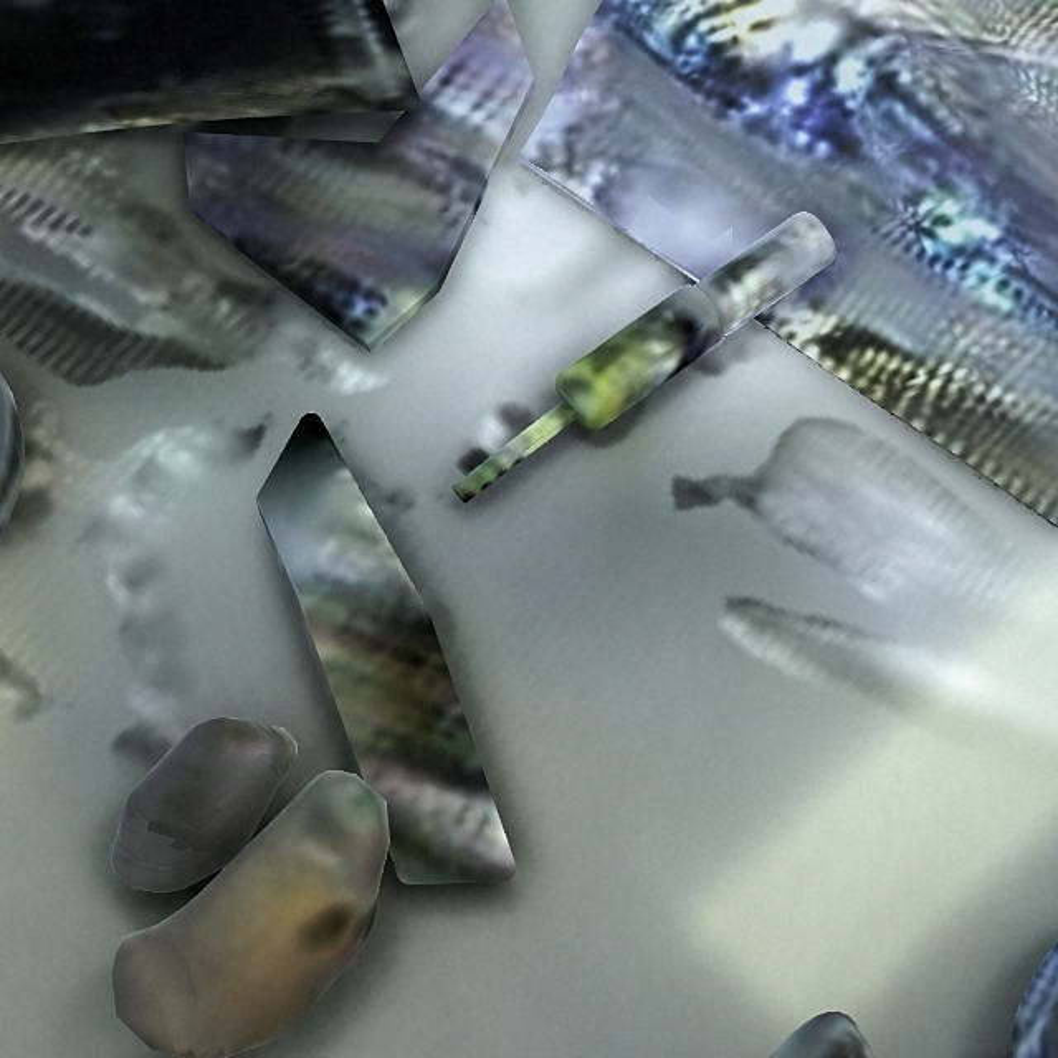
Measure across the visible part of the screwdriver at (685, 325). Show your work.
Physical span ≈ 11.7 cm
Endpoints: (453, 490), (824, 227)
Span in pixels = √((824 − 453)² + (490 − 227)²) = 455 px
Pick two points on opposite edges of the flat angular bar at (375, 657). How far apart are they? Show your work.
Physical span ≈ 3.1 cm
Endpoints: (319, 678), (436, 636)
Span in pixels = √((436 − 319)² + (678 − 636)²) = 124 px
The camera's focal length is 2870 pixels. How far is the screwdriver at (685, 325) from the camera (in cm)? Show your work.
Depth = focal length × physical span / span in pixels = 2870 × 11.7 / 455 = 73.8 cm
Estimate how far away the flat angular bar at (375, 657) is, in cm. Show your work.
Depth = focal length × physical span / span in pixels = 2870 × 3.1 / 124 = 71.8 cm
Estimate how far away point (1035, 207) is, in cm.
74.0
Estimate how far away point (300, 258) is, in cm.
76.6
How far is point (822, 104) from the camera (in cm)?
76.3
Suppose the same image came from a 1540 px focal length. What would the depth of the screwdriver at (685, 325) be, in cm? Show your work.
Depth = focal length × physical span / span in pixels = 1540 × 11.7 / 455 = 39.6 cm
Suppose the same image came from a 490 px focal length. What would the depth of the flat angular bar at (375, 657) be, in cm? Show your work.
Depth = focal length × physical span / span in pixels = 490 × 3.1 / 124 = 12.2 cm
